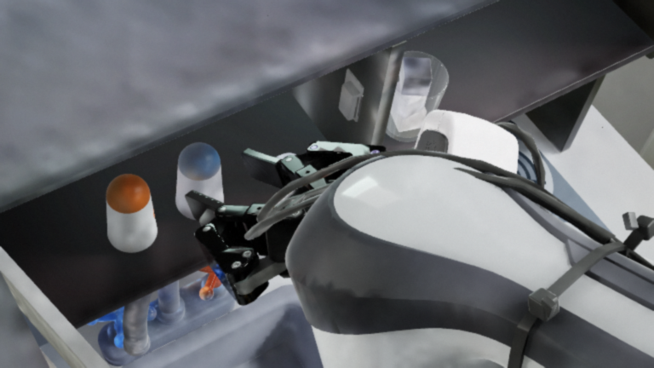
| the white bottle located at (135, 221) width | 0.032 m |
